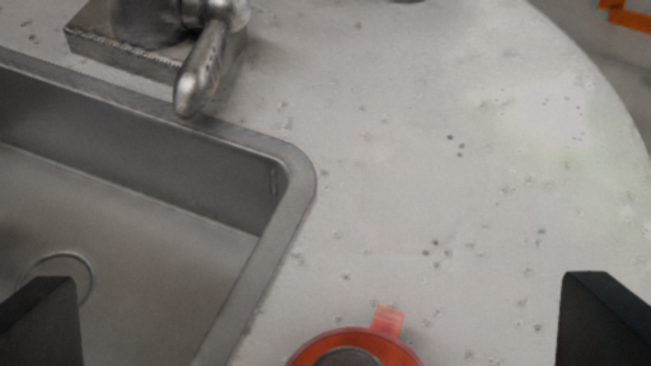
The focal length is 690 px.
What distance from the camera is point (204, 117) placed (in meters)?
0.366

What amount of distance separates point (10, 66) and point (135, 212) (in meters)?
0.106

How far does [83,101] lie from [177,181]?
0.220 ft

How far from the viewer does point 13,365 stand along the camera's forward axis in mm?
96

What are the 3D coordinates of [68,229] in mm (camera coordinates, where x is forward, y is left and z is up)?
(401, 150, -27)

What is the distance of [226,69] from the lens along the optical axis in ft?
1.269

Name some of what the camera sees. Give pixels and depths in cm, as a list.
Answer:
- tap lever (200, 64): 33.8 cm

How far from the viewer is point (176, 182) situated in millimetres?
395

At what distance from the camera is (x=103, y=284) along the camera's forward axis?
380 mm

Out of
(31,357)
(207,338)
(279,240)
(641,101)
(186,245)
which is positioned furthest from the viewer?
(641,101)

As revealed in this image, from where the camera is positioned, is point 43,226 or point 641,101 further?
point 641,101

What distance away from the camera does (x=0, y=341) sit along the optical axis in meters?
0.092

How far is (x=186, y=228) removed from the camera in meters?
0.403

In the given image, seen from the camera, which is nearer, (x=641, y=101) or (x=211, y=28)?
(x=211, y=28)

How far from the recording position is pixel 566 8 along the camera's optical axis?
4.262ft

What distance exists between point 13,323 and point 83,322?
0.947ft

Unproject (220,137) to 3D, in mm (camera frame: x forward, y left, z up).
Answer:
(357, 54, 23)

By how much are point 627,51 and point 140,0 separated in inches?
43.17
